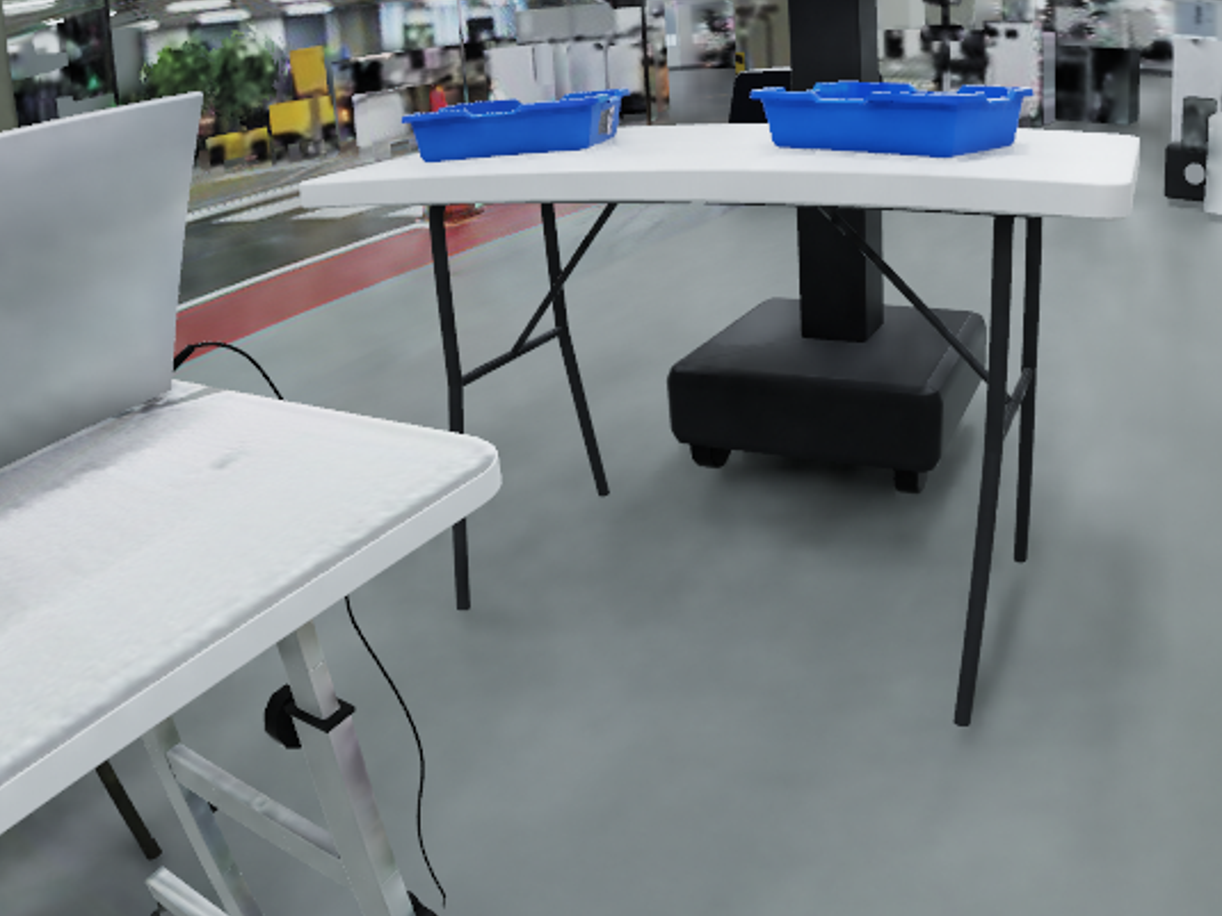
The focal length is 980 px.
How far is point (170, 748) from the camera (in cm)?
70.3
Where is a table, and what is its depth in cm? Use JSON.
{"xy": [35, 556], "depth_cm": 40.7}
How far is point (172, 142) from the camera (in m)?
0.51
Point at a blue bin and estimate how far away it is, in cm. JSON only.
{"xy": [880, 115], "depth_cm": 113.3}
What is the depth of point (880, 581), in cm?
170.5
